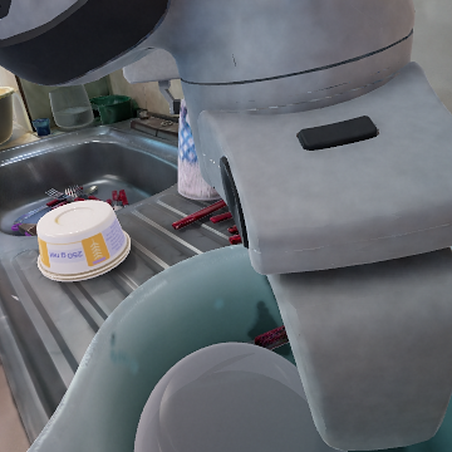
20 centimeters: is the white plastic tub wider than that? no
Report the depth value at the translucent container at pixel (72, 109). 91.1 centimeters
Which is at less depth: the green slotted container at pixel (104, 107) or the white plastic tub? the white plastic tub
